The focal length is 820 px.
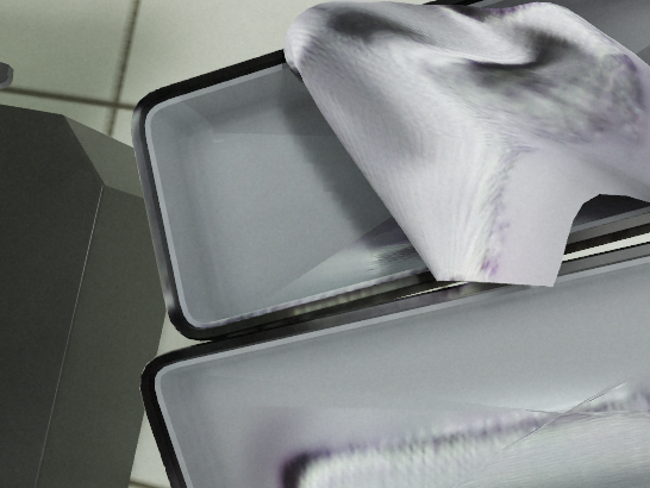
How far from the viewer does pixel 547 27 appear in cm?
17.0

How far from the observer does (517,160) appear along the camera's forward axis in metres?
0.16

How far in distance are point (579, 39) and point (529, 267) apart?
0.159ft

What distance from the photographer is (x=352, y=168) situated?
210 mm

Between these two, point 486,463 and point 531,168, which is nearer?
point 531,168

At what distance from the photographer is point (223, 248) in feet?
0.71

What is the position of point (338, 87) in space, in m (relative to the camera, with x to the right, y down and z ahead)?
(0.003, -0.033, 0.174)

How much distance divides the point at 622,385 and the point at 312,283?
77mm

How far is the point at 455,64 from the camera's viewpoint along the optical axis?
0.541 ft

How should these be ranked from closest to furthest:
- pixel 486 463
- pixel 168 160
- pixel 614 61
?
pixel 614 61, pixel 486 463, pixel 168 160

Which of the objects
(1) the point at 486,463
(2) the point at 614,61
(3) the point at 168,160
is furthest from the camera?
(3) the point at 168,160

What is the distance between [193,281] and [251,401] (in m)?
0.03

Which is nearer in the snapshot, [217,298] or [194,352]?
[194,352]

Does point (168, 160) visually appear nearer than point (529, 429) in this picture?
No

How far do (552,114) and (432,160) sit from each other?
0.03 metres

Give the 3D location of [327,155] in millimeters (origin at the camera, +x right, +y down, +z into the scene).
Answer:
(1, -23, 212)

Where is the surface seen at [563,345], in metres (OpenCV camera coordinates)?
(0.054, 0.023, 0.183)

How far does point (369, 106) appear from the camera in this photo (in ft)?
0.56

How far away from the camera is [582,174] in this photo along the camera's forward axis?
0.549 ft

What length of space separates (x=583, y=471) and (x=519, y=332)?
0.03m

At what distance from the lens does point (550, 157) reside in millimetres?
165

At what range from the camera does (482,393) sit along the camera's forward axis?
7.34 inches

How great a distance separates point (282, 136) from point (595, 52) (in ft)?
0.27
